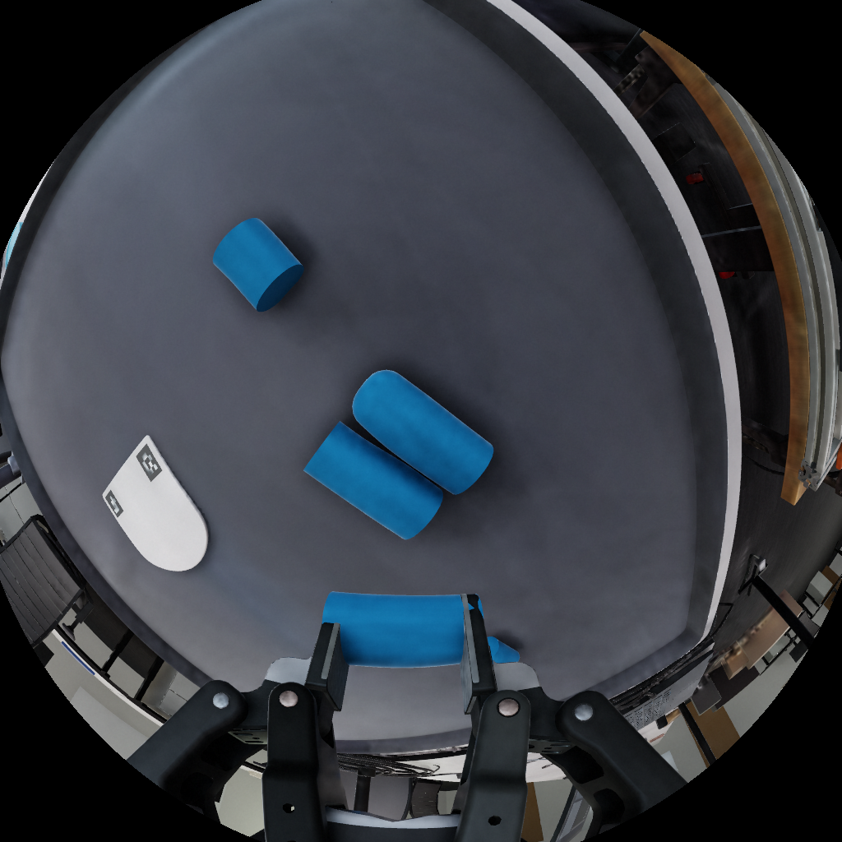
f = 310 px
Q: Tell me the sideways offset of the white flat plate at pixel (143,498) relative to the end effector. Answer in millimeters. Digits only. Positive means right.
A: -196
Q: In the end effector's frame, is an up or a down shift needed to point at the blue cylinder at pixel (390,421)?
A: up
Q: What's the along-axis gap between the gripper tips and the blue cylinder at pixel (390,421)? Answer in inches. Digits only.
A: 1.6
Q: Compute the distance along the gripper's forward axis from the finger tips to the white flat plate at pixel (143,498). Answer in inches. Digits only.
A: 2.4
